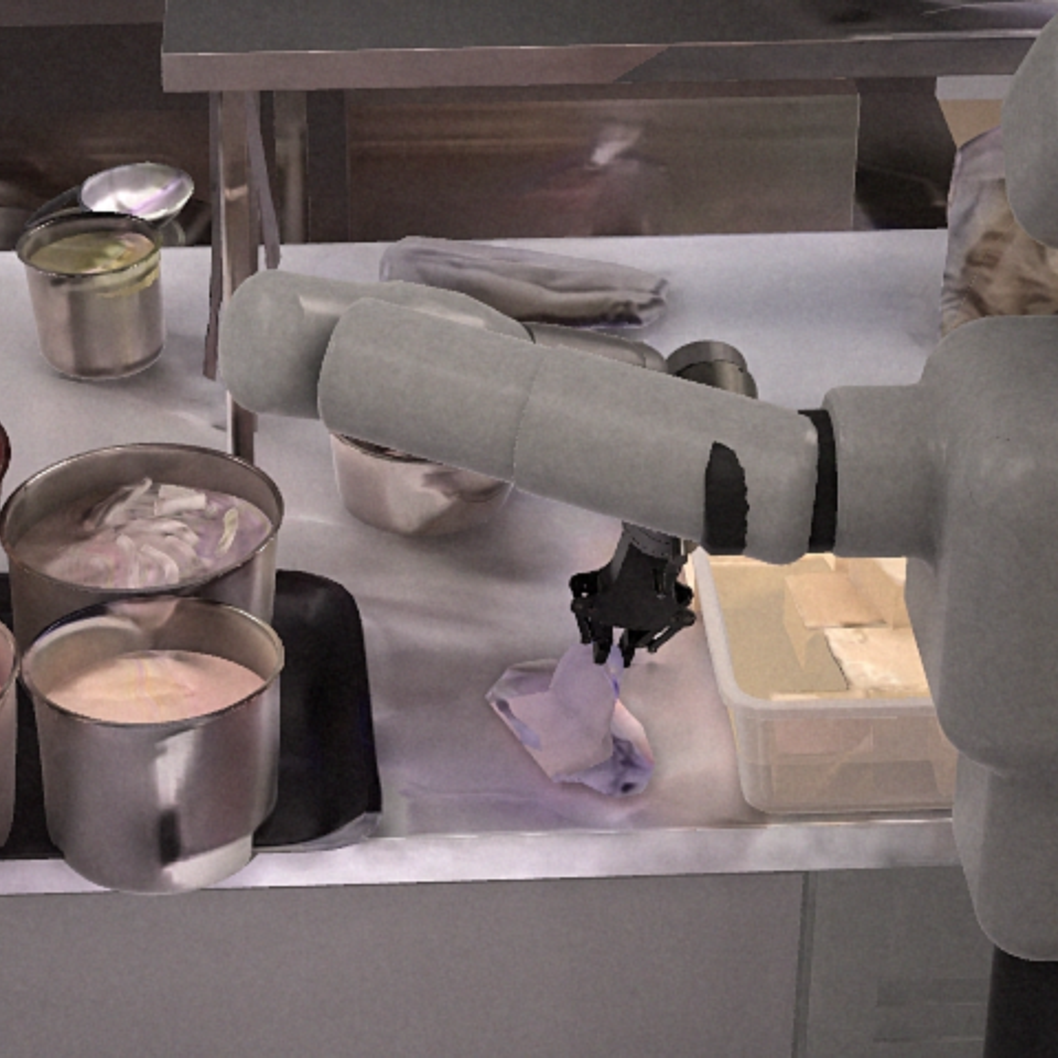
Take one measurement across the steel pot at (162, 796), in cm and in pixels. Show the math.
Real size ~ 16.1 cm
Edge pixels: (40, 745), (279, 745)
Apparent size = 279 - 40 = 239 px
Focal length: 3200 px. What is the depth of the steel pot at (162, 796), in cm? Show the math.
Distance from the camera = focal length * real size / apparent size = 3200 * 16.1 / 239 = 215.6 cm
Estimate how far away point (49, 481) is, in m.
2.377
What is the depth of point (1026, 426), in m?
1.759
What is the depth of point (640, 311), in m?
2.840
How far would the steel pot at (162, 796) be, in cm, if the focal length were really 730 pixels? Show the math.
Distance from the camera = focal length * real size / apparent size = 730 * 16.1 / 239 = 49.2 cm
